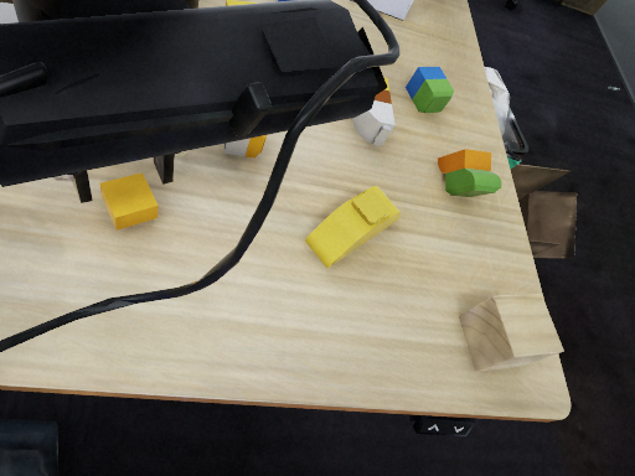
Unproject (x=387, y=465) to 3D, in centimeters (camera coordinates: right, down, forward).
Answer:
(18.1, 58.8, 117.9)

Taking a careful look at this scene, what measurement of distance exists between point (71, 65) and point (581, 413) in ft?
5.579

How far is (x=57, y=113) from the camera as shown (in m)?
0.123

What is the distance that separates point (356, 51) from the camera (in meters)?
0.178

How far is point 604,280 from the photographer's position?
1763 mm

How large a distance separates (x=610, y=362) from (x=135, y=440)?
1.525 m

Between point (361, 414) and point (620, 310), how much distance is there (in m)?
1.151

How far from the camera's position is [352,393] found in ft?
1.145

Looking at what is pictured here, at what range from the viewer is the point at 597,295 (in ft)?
5.615

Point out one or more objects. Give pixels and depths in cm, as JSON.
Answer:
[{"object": "yellow toy car", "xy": [339, 224], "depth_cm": 38.1}, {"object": "plain wooden cube", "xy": [521, 336], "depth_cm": 35.9}]

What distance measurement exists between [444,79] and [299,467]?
96.5cm

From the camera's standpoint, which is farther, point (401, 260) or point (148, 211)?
point (401, 260)

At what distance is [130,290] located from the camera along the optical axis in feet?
1.095

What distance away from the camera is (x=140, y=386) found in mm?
306

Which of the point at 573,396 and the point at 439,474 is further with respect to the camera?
the point at 573,396

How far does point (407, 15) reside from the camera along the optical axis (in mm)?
622

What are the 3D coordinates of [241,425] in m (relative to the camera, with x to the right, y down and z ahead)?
(-0.186, 0.459, 1.115)

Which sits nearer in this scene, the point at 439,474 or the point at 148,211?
the point at 148,211
